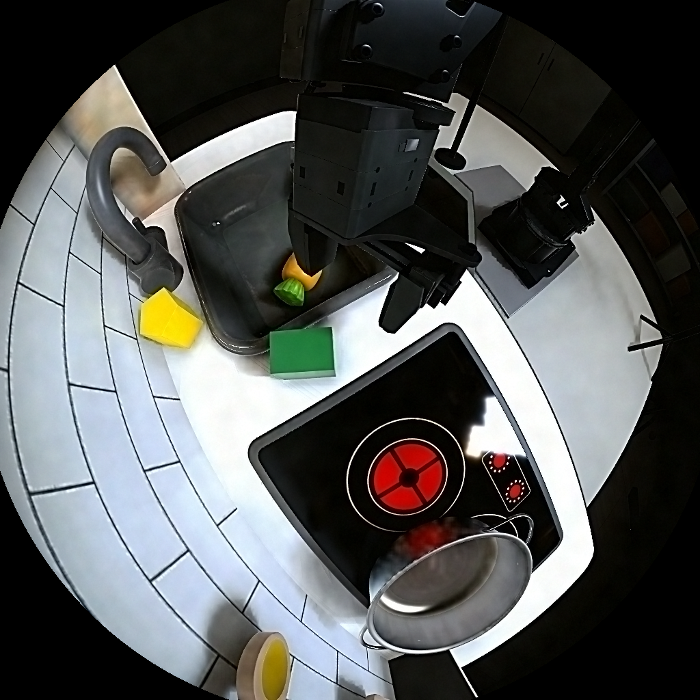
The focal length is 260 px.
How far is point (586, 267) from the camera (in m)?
0.372
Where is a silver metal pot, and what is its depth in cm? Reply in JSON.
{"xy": [428, 568], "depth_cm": 14.7}
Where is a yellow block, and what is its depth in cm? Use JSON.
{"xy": [184, 325], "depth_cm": 16.8}
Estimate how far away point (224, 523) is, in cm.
13.2
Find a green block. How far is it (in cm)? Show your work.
Position in the image: (310, 362)
Edge pixels: (270, 356), (334, 351)
Size in pixels = √((334 - 270)² + (356 - 351)²) = 64 px
Real size ≈ 3.9 cm
Distance = focal length × real size / size in pixels = 260 × 3.9 / 64 = 15.8 cm
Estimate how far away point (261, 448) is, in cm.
16.8
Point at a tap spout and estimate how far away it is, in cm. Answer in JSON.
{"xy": [145, 146], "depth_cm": 12.5}
